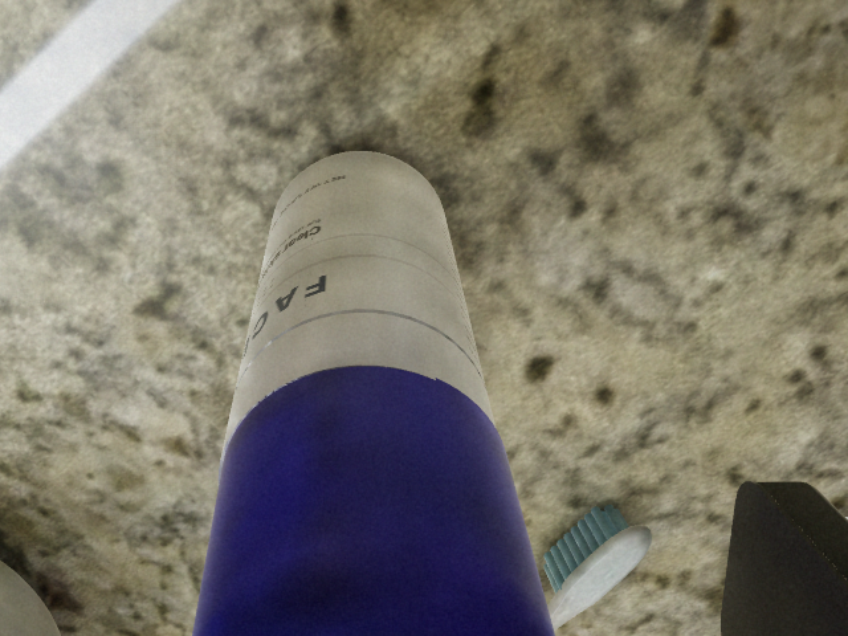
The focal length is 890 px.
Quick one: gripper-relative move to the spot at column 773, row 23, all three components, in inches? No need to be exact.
3 inches to the right, 2 inches up and 3 inches forward, relative to the hand.

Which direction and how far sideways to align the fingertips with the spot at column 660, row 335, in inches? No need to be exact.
Around 3 inches to the right.

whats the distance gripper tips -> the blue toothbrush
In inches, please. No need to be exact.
5 inches away.

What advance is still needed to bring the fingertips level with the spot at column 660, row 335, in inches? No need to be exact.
Approx. 4 inches.

